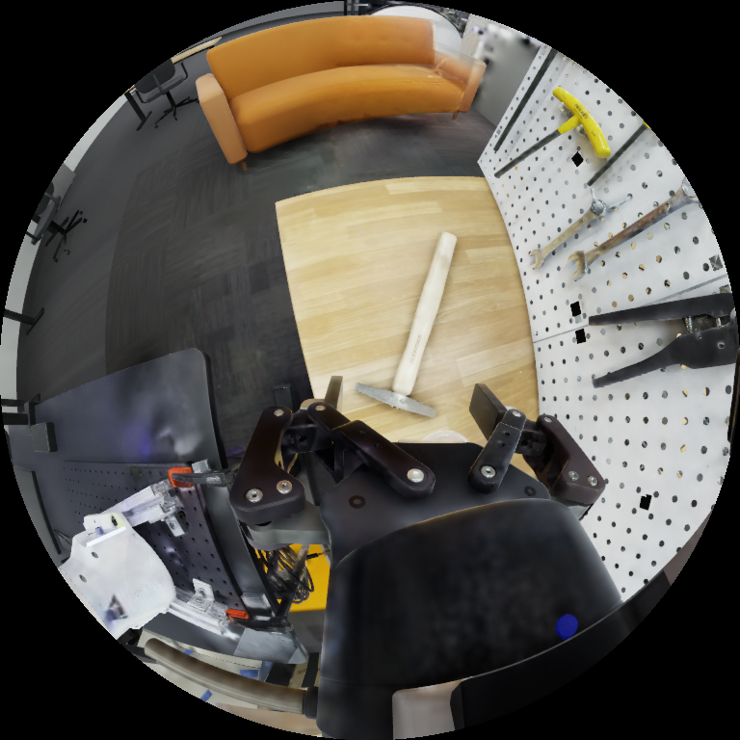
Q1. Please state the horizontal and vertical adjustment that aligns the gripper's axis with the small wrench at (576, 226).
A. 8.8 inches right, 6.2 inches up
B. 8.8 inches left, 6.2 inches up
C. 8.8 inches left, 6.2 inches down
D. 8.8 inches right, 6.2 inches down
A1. A

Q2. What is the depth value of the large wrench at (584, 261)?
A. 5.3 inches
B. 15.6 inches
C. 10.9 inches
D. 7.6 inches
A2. D

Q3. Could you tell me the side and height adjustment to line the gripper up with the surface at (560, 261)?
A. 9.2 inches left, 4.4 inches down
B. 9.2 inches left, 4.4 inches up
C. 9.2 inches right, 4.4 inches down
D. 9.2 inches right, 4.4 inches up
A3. D

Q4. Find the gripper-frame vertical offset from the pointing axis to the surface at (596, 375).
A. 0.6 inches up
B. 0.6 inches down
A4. B

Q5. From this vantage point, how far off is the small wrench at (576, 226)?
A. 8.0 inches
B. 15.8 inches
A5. A

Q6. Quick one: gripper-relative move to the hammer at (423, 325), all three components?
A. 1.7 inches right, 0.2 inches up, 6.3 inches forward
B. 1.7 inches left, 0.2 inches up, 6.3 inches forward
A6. A

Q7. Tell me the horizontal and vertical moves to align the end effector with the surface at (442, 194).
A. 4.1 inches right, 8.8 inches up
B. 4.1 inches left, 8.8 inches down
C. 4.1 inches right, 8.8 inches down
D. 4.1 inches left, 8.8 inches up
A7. A

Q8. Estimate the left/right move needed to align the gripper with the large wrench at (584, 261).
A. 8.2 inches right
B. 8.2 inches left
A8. A

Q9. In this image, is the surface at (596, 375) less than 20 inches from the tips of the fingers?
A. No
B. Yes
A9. B

